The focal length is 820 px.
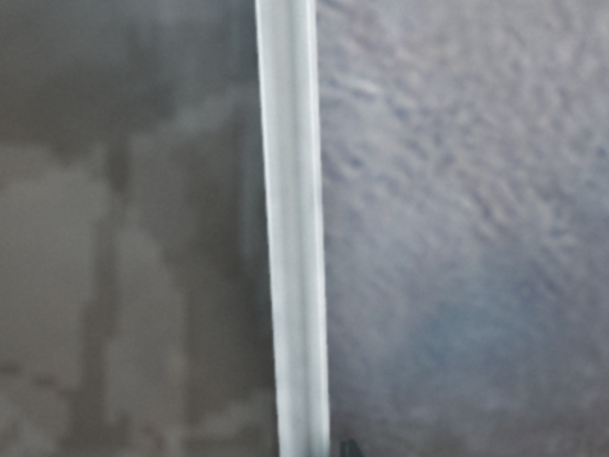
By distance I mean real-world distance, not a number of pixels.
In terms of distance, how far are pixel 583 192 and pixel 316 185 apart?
0.068m

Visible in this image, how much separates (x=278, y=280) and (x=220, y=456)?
0.067 m

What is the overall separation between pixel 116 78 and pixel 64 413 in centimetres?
6.9

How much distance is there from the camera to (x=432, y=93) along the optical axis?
0.498ft

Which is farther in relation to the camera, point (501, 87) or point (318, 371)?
point (501, 87)

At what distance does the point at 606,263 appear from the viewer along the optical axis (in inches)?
6.33

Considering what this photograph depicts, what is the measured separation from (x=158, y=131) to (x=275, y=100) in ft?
0.153

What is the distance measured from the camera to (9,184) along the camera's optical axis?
15.6cm

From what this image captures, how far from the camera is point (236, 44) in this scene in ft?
0.484

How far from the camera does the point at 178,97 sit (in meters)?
0.151

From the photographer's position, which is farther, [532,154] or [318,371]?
[532,154]

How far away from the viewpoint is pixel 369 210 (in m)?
0.160

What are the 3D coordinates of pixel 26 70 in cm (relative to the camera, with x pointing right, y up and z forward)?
(-4.9, 2.8, 15.0)

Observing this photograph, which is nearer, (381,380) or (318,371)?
(318,371)

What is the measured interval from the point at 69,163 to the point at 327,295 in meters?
0.055

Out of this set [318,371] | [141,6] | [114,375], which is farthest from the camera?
[114,375]

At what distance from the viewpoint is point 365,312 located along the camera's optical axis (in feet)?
0.547

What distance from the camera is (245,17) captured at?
0.146 meters

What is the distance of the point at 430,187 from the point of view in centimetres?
15.8

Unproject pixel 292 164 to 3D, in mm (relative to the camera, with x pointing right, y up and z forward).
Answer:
(-2, 9, 113)

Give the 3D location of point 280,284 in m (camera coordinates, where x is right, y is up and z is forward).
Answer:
(-0.003, -0.008, 0.119)

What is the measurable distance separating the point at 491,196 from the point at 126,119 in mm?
70

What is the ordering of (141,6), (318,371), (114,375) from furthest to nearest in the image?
1. (114,375)
2. (141,6)
3. (318,371)
